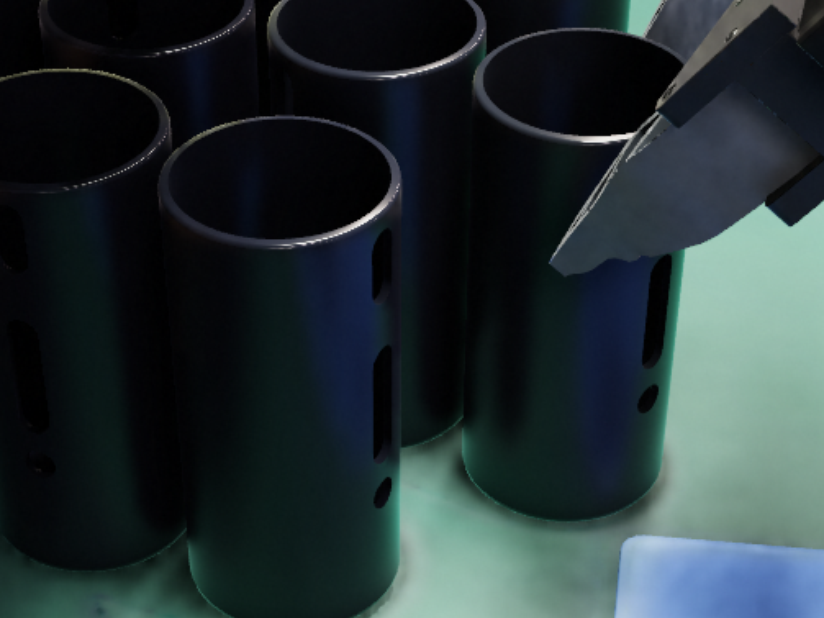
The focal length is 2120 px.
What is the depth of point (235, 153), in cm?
47.2
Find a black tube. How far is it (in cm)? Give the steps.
Location: (318, 371)
Edges: (173, 374), (401, 374)
Size in pixels = 401 - 173 = 228 px
Real size ≈ 5.1 cm
Depth = focal length · real size / size in pixels = 2120 · 5.1 / 228 = 47.4 cm
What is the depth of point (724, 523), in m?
0.54
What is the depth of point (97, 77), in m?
0.48
